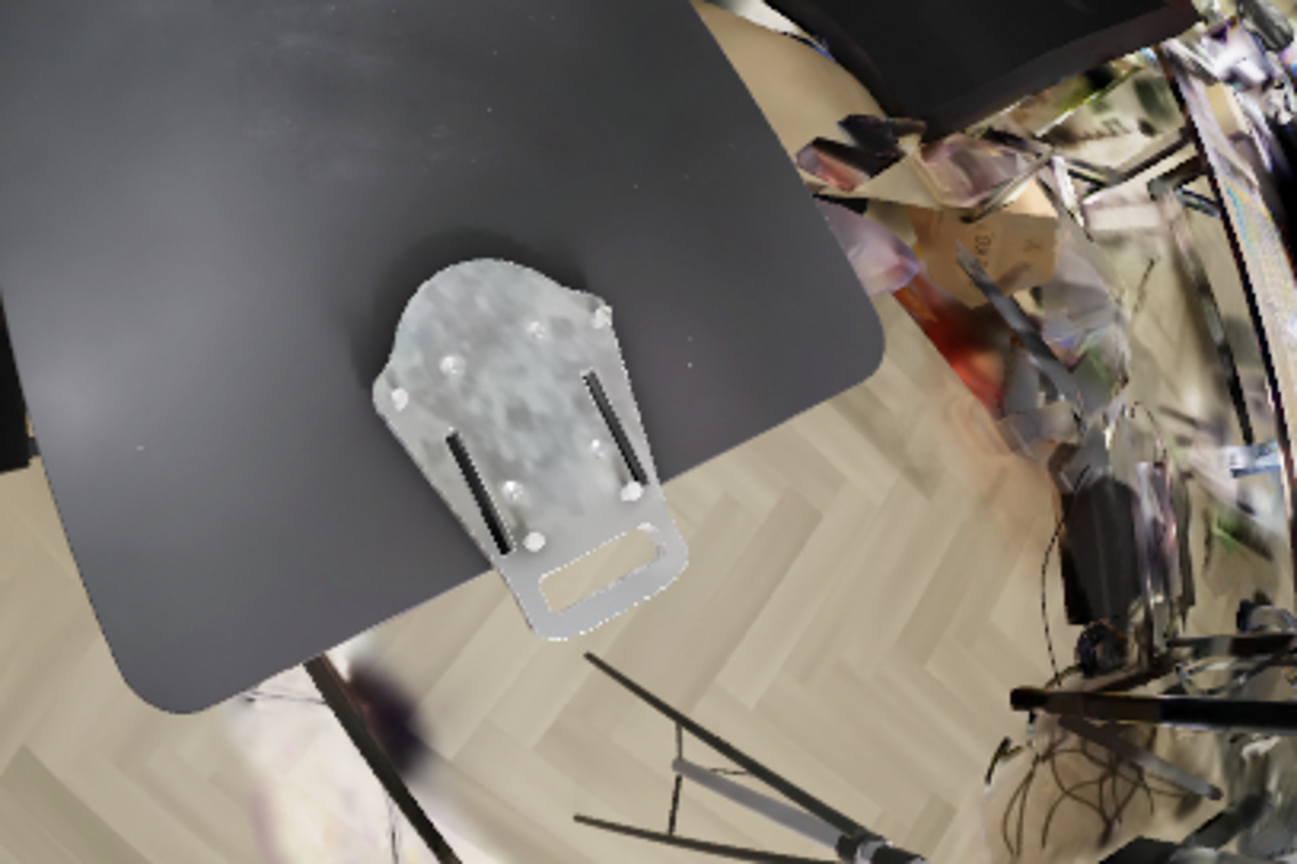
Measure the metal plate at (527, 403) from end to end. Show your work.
True span ≈ 28.4 cm
Opposite edges: (433, 274), (656, 592)
Span in the image = sqrt((656 - 433)^2 + (592 - 274)^2) = 388 px
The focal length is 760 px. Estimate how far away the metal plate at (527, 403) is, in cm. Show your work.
Depth = focal length * true span / span in the image = 760 * 28.4 / 388 = 55.6 cm
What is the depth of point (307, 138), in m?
0.550
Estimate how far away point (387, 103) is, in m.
0.576
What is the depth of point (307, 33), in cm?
56.6
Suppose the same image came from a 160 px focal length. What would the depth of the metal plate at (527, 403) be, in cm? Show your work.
Depth = focal length * true span / span in the image = 160 * 28.4 / 388 = 11.7 cm
